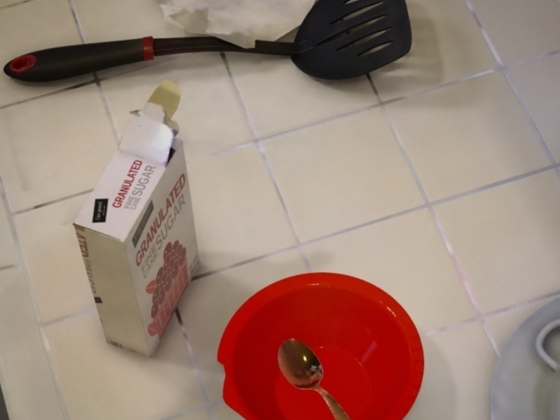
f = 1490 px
From where the picture was taken, the point at (557, 42) is about 1.30 m away.
Measured from the camera, the sugar box at (152, 207) is 1.04 m away.
The z-distance from the camera to the point at (262, 280) is 1.18 m.
In camera coordinates, the metal spoon at (292, 360) has a depth of 1.12 m.
In this image, the depth of the spatula at (316, 26) is roughly 1.30 m.
From where the picture was taken, the point at (237, 122) is about 1.26 m away.
From the viewpoint of this photo, the point at (215, 82) is 1.29 m away.
